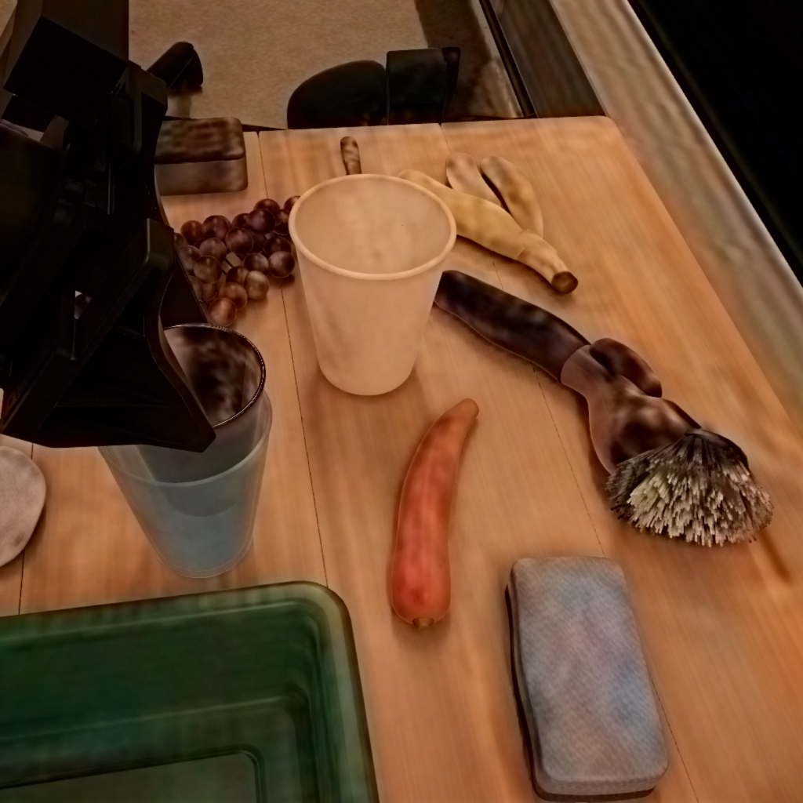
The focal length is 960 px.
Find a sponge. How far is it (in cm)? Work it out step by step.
Position in the image: (567, 598)
Opposite edges: (514, 691), (646, 665)
Size in pixels = √((646 - 514)² + (691 - 665)²) = 135 px
True size ≈ 6.2 cm
Distance from the camera = focal length · true size / size in pixels = 960 · 6.2 / 135 = 44.1 cm
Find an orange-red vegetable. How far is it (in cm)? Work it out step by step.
Position in the image: (427, 561)
Opposite edges: (399, 507), (450, 515)
Size in pixels = √((450 - 399)² + (515 - 507)²) = 52 px
True size ≈ 2.7 cm
Distance from the camera = focal length · true size / size in pixels = 960 · 2.7 / 52 = 49.8 cm
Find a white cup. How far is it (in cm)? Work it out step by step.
Position in the image: (365, 339)
Opposite edges: (360, 174), (406, 378)
Size in pixels = √((406 - 360)² + (378 - 174)²) = 209 px
True size ≈ 12.3 cm
Distance from the camera = focal length · true size / size in pixels = 960 · 12.3 / 209 = 56.5 cm
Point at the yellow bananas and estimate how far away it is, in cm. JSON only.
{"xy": [491, 225], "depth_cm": 66.9}
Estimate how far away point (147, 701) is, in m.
0.43
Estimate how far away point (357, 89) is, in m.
1.57
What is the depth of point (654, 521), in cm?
51.3
